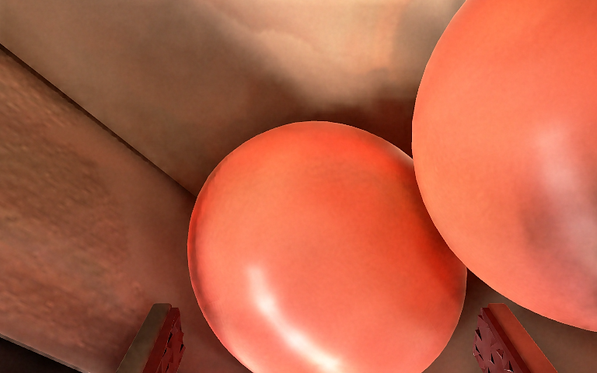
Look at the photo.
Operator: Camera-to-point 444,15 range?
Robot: 12.2 cm
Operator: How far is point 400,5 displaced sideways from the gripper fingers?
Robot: right by 2.0 cm
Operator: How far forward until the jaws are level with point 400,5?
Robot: 2.9 cm
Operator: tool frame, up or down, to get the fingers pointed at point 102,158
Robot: up
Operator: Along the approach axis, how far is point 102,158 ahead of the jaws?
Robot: 4.5 cm
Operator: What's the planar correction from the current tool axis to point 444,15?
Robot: right by 3.2 cm; up by 8.6 cm
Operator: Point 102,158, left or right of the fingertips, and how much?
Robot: left by 8.0 cm
